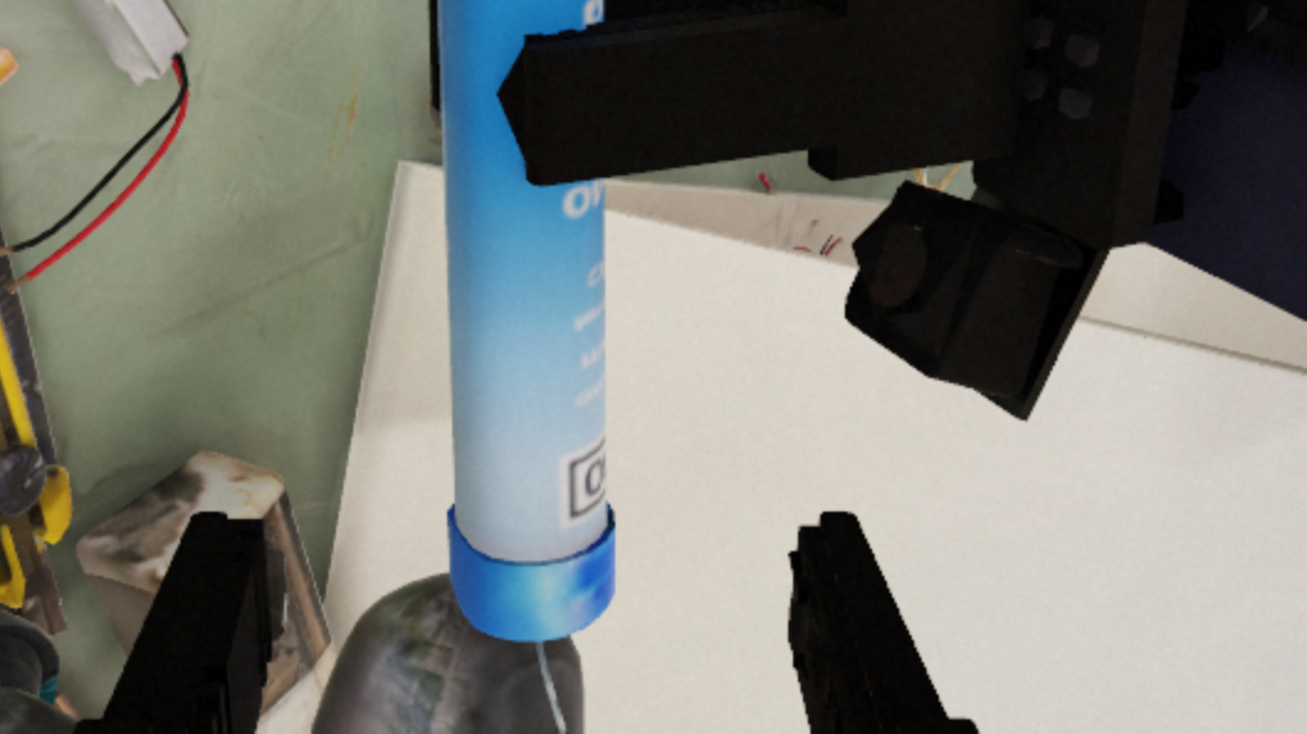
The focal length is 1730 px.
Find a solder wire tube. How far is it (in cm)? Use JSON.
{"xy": [512, 371], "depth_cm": 21.0}
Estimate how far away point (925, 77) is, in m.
0.206
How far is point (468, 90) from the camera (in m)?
0.199
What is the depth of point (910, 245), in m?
0.240
